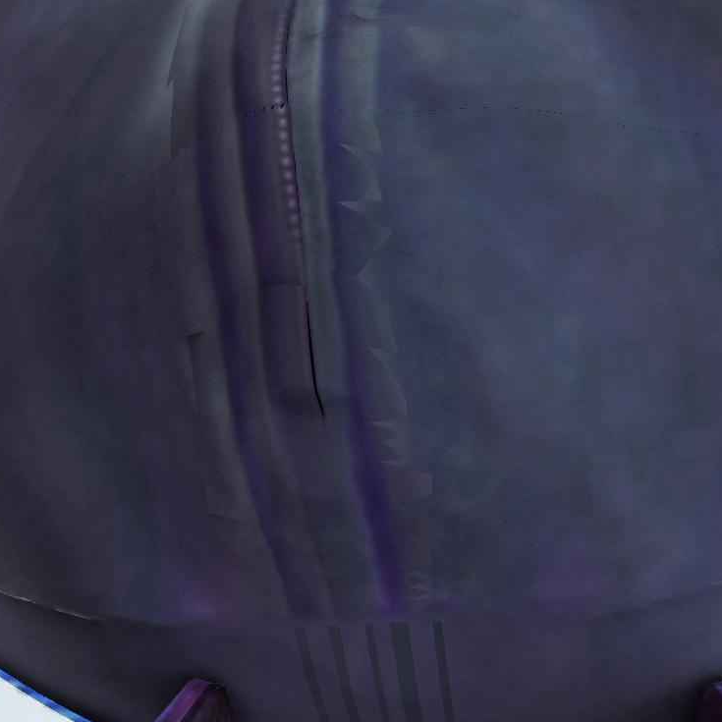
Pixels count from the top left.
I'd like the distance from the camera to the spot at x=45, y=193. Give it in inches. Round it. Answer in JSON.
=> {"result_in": 3}
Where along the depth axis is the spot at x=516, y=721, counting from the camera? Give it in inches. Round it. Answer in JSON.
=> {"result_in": 2}
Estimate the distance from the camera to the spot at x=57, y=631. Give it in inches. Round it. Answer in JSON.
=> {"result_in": 3}
